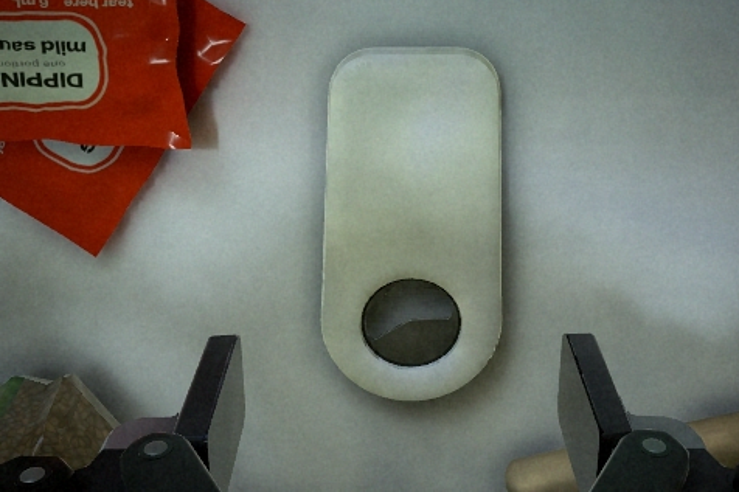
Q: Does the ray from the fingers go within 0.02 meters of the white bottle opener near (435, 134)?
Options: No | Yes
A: No
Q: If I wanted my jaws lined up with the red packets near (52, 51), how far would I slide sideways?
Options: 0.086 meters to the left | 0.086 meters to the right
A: 0.086 meters to the left
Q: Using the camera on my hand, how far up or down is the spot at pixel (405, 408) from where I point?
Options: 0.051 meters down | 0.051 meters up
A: 0.051 meters down
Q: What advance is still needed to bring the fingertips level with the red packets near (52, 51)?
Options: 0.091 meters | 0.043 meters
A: 0.043 meters
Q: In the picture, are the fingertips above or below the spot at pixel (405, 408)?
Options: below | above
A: above
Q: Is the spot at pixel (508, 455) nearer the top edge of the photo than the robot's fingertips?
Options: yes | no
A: no
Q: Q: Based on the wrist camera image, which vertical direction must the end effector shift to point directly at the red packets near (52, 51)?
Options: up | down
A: up
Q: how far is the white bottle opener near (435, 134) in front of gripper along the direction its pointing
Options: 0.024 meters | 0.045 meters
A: 0.045 meters
